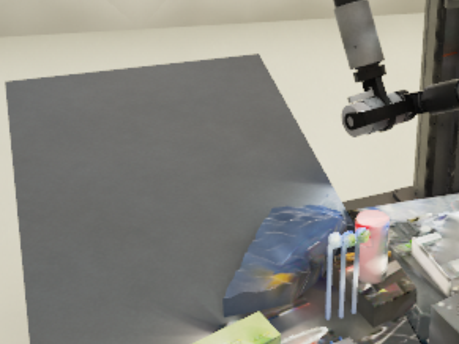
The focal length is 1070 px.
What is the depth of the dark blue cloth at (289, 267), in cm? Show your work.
True size ~ 13.0 cm
Endpoints: (249, 246), (316, 282)
Size in the image = sqrt((316 - 249)**2 + (282 - 246)**2) = 76 px
Distance = focal length * true size / size in the image = 1070 * 13.0 / 76 = 183.0 cm
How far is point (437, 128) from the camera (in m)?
2.509
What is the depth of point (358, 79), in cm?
194.5
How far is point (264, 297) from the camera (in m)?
1.733
